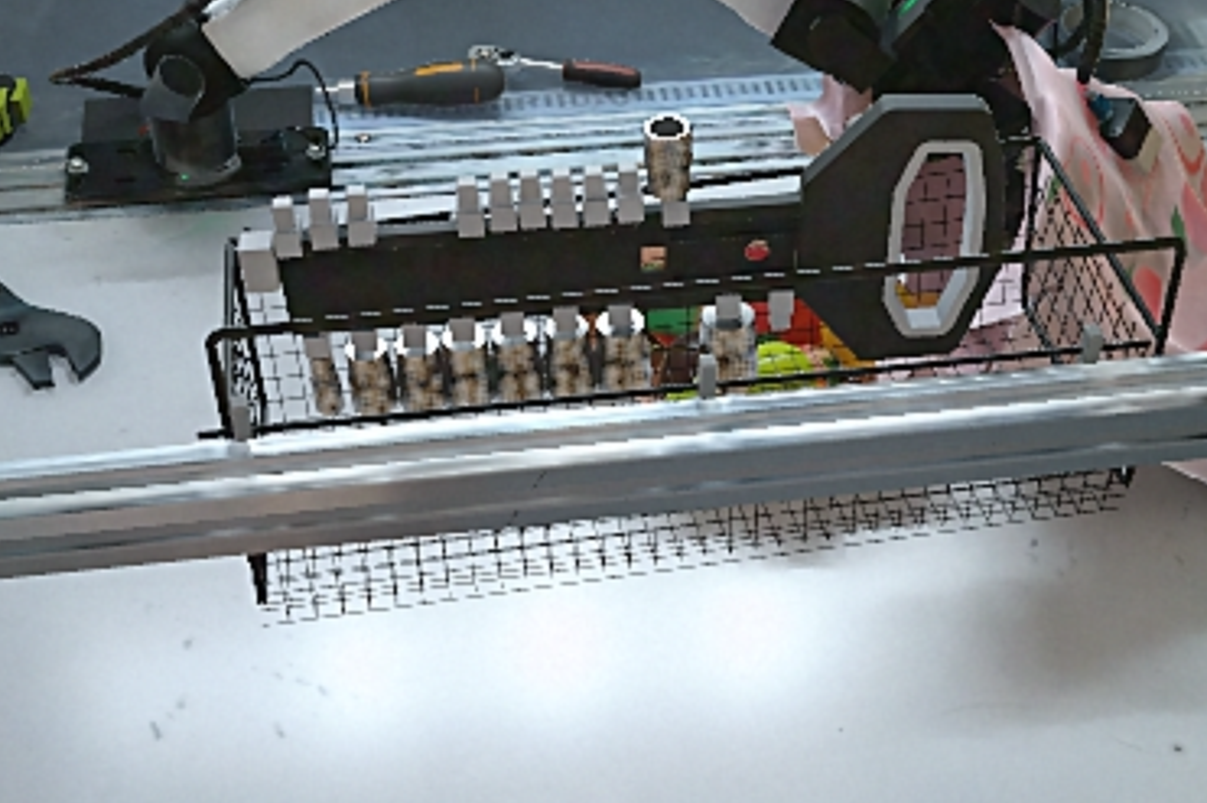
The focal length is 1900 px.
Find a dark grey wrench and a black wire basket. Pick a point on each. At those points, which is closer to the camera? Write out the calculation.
Dark grey wrench: at (30, 349), depth ≈ 131.0 cm
Black wire basket: at (242, 404), depth ≈ 66.7 cm
Comparison: 66.7 < 131.0
Closer: black wire basket
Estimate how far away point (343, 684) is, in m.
1.130
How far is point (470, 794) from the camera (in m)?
1.078
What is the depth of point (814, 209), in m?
0.793
